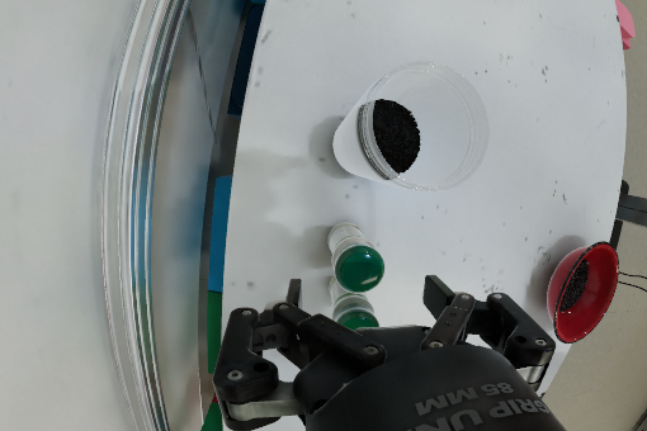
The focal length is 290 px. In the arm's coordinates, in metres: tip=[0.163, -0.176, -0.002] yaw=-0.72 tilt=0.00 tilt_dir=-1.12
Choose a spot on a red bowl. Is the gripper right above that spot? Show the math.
Red bowl: at (608, 266)
Going straight down, the gripper lands at: (359, 277)
Gap right in the picture ≈ 0.412 m
Gap up in the picture ≈ -0.050 m (measured in the arm's xy plane; from this camera angle, the point appears above the landing spot)
Picture right, in the arm's axes = (cos(yaw), sin(yaw)) = (cos(-0.72), sin(-0.72)) = (0.752, -0.659)
Picture up, in the arm's axes = (-sin(yaw), cos(yaw)) = (0.659, 0.752)
Move = gap right × picture right + gap up × picture up = 0.412 × (0.752, -0.659) + (-0.050) × (0.659, 0.752) = (0.277, -0.309) m
Goal = tip + move = (0.163, -0.176) + (0.277, -0.309) = (0.440, -0.485) m
Distance to move = √(0.277² + (-0.309)²) = 0.415 m
Lined up (within 0.02 m)? 0.415 ≥ 0.02, so no
